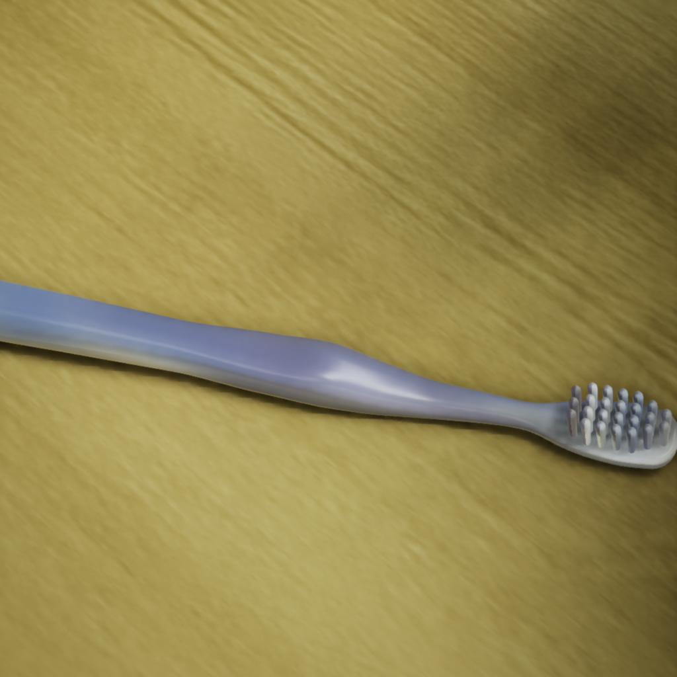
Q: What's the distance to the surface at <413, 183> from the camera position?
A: 22.4 in
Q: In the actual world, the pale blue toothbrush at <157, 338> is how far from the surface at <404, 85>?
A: 4.6 in
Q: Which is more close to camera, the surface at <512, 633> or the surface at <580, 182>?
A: the surface at <512, 633>
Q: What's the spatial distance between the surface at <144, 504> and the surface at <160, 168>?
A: 4.1 in
